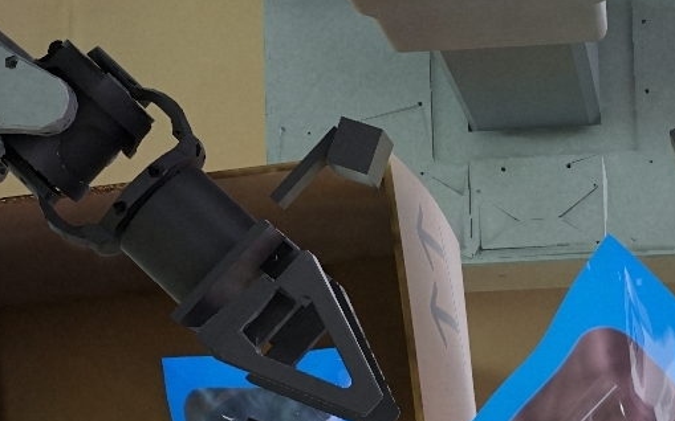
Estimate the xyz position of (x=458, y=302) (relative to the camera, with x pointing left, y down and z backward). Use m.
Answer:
(-0.092, 0.070, -1.898)

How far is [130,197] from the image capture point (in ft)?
4.053

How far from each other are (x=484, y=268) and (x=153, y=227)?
107.7 centimetres

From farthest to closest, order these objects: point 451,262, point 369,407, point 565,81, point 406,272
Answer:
point 565,81
point 451,262
point 406,272
point 369,407

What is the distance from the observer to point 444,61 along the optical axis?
1.995m

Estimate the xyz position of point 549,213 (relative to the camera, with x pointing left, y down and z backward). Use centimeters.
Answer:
(-19.3, 0.3, -226.8)

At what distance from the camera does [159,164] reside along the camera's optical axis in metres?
1.240

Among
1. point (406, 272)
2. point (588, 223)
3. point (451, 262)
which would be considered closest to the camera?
point (406, 272)

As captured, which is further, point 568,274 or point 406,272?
point 568,274

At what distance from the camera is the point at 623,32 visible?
228.7 cm

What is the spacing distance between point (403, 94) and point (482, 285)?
0.222m

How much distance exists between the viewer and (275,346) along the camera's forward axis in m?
1.284

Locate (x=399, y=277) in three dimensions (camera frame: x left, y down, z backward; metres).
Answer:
(-0.040, 0.043, -1.617)

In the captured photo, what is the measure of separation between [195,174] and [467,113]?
39.28 inches

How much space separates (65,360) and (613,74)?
1.883 feet

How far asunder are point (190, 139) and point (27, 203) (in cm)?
43.0

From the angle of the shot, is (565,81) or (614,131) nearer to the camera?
(565,81)

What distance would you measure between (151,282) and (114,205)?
835 mm

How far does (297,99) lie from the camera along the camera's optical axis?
2320 millimetres

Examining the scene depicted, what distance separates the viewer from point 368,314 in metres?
2.059

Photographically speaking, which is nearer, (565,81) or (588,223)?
(565,81)

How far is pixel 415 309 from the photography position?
5.353 ft

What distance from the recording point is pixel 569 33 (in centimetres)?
183.3
